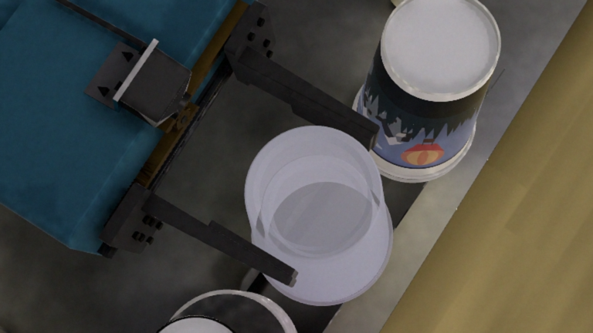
> Distance of the point at (168, 93) relative to the point at (85, 111), in cm? No need to be exact.
Approximately 5 cm
> Find out if the point at (116, 274) is farther than 20 cm from the camera
Return a boolean.
True
> I'd like the distance from the camera to the point at (26, 290). (Unit: cm) No need to be exact.
Approximately 45 cm
> Which is the closer of the two, the point at (326, 66) or the point at (215, 50)?
The point at (215, 50)
